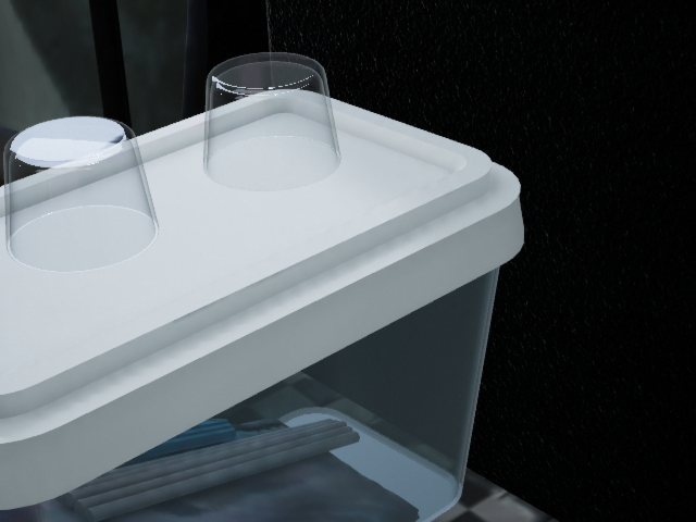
Input: From the camera's point of view, is the point at x=483, y=494 or the upturned clear cup at x=255, y=146 farther away?
Output: the point at x=483, y=494
Input: I want to know how far the point at x=200, y=175 is from the camera.
Output: ~83.0 centimeters
Input: Estimate how far from the lens the point at x=674, y=404 is.
Output: ~89.8 centimeters
Input: What is the depth value of the point at x=498, y=501?
Output: ~91.9 centimeters
Input: Which is nearest the camera out of the point at x=213, y=9 and the point at x=362, y=157?
Output: the point at x=362, y=157
Input: Check whether the distance from the camera to the point at x=607, y=319 exceeds 70 centimeters. (yes/no)
Output: yes
Input: What's the distance between the upturned clear cup at x=255, y=146 and the point at x=498, y=501?
Output: ~28.7 centimeters
Input: how far between the point at x=362, y=157 and the point at x=213, y=9
Output: ~40.8 centimeters
